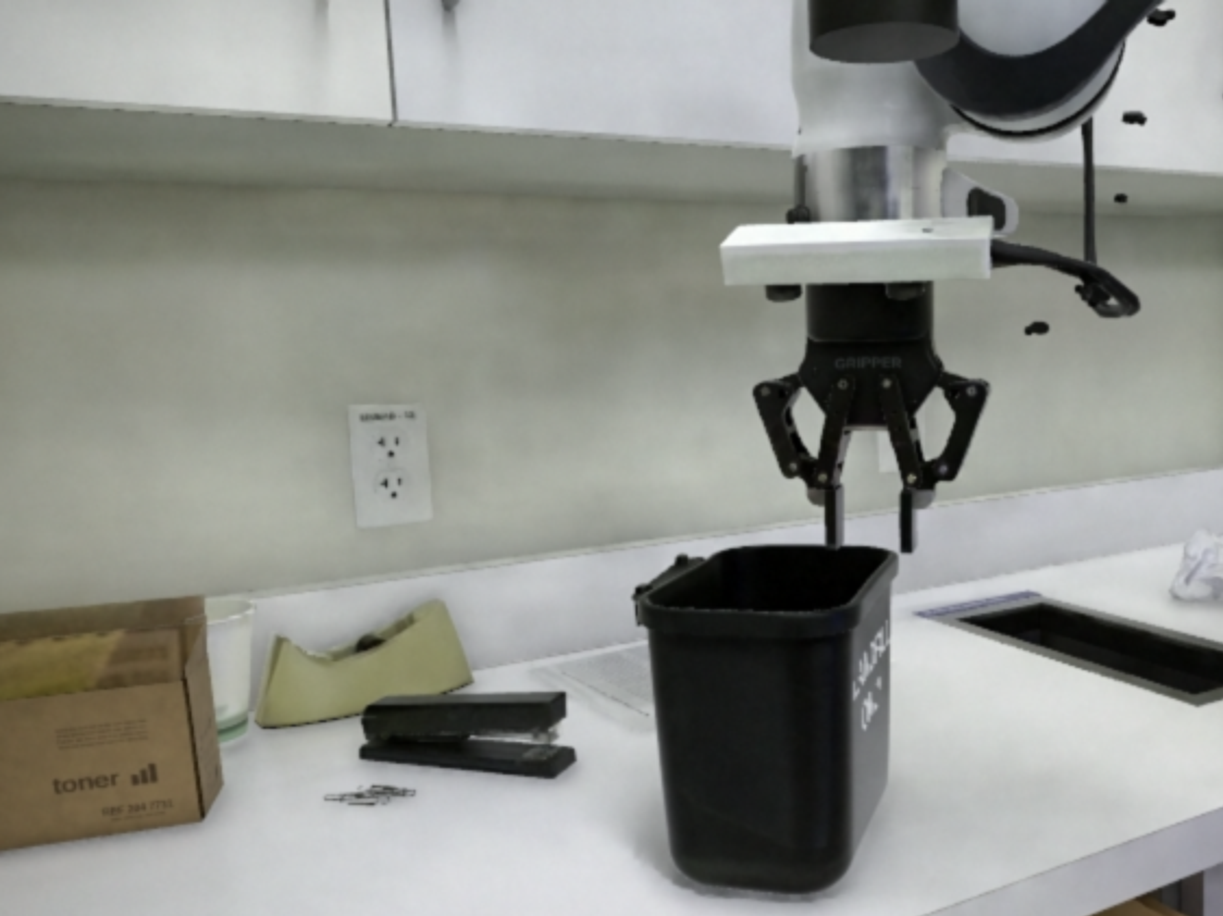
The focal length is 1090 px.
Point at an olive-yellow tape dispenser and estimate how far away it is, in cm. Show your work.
Location: (410, 653)
Edge pixels: (261, 684), (460, 643)
Apparent size = √((460 − 261)² + (684 − 643)²) = 203 px
Physical size ≈ 16.9 cm
Depth = focal length × physical size / apparent size = 1090 × 16.9 / 203 = 90.7 cm
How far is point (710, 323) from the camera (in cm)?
119.3
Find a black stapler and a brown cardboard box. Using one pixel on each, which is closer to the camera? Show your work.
Black stapler: at (386, 734), depth ≈ 83.2 cm
Brown cardboard box: at (1, 684), depth ≈ 68.7 cm
Depths: 68.7 < 83.2
Closer to the camera: brown cardboard box
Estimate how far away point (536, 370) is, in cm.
110.1
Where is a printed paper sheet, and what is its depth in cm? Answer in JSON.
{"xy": [623, 690], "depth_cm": 97.6}
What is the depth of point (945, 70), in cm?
49.6
